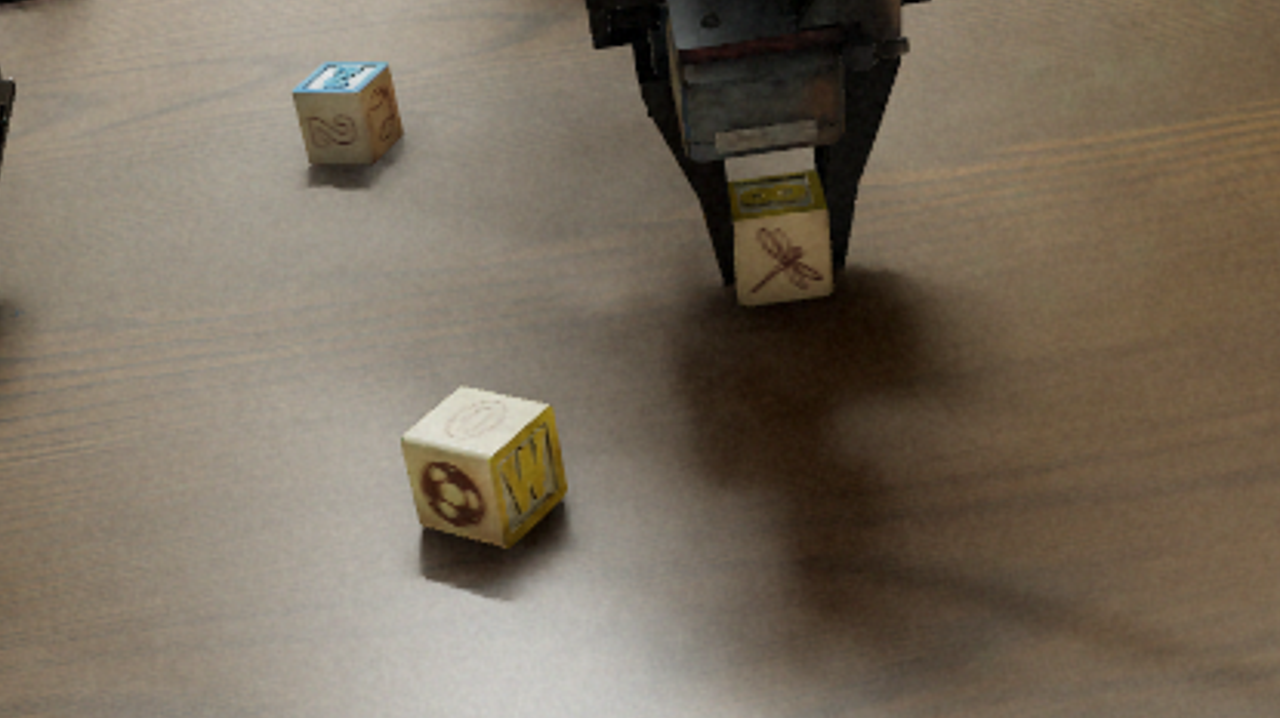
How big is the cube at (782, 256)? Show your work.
Real size ≈ 4.2 cm
Endpoints: (776, 175), (786, 301)
Size in the image = sqrt((786 - 776)^2 + (301 - 175)^2) = 126 px
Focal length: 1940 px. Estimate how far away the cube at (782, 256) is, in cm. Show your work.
Depth = focal length * real size / size in the image = 1940 * 4.2 / 126 = 64.7 cm
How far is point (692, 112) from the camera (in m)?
0.507
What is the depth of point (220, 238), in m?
0.720
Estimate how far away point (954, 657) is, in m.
0.462
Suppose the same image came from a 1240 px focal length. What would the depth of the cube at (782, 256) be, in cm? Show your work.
Depth = focal length * real size / size in the image = 1240 * 4.2 / 126 = 41.3 cm
